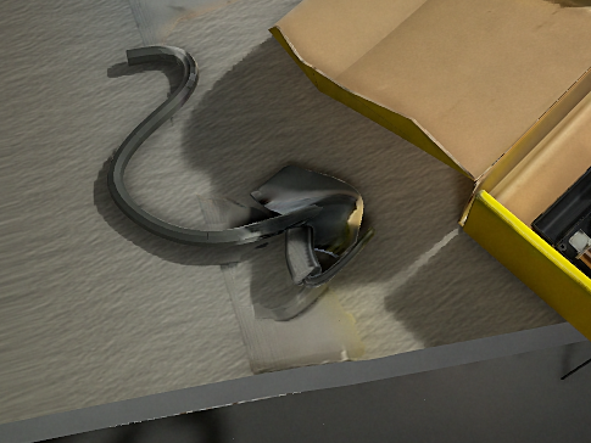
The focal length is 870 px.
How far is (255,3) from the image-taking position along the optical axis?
1.920 ft

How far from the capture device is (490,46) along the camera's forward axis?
0.53m

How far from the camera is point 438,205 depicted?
532 millimetres

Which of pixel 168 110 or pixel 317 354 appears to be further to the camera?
pixel 168 110

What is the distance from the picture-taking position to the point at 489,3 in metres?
0.55

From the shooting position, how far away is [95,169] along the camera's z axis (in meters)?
0.54

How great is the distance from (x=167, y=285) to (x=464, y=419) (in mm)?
615

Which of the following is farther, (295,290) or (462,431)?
(462,431)

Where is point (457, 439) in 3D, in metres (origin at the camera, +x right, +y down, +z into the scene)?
(0.189, 0.255, 1.017)

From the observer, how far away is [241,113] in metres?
0.55

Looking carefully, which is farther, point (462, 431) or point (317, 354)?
point (462, 431)

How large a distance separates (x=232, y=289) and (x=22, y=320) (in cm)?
12.2

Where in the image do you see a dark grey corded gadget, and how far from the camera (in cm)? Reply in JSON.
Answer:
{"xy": [322, 237], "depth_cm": 50.4}

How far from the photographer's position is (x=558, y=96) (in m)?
0.50

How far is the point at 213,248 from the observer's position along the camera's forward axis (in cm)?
52.0

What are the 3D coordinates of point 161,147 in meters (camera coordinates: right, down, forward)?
(-0.084, -0.046, 0.544)

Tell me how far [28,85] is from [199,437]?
57.1 cm

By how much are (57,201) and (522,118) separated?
10.98 inches
